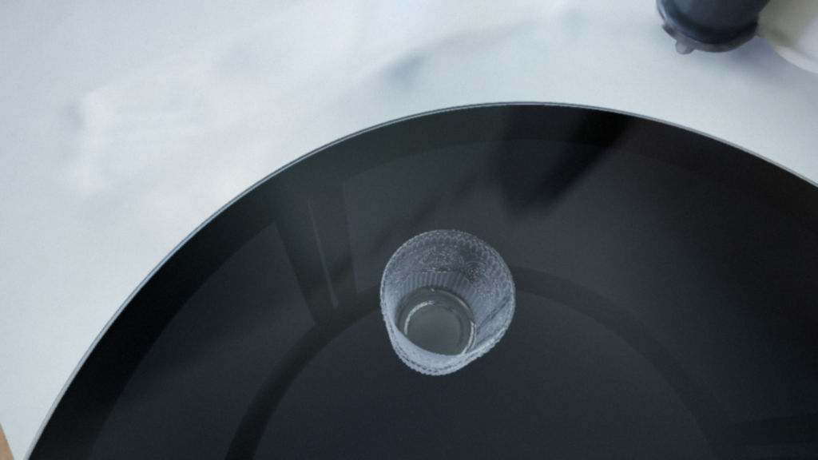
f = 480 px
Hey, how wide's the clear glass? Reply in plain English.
Looks like 79 millimeters.
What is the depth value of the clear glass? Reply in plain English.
Estimated at 357 millimeters.
